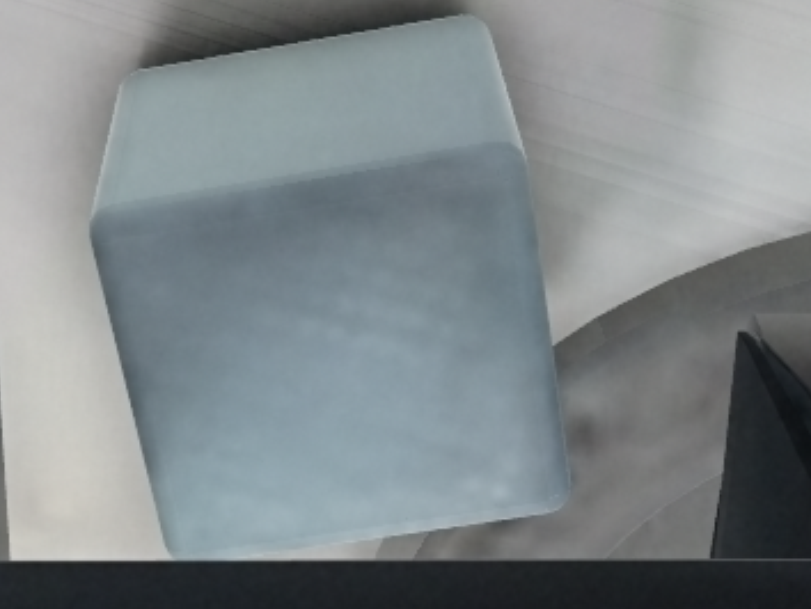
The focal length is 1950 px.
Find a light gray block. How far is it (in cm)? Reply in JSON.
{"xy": [273, 291], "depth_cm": 10.7}
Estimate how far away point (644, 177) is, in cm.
13.1
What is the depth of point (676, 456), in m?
0.14
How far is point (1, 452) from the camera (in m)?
0.10
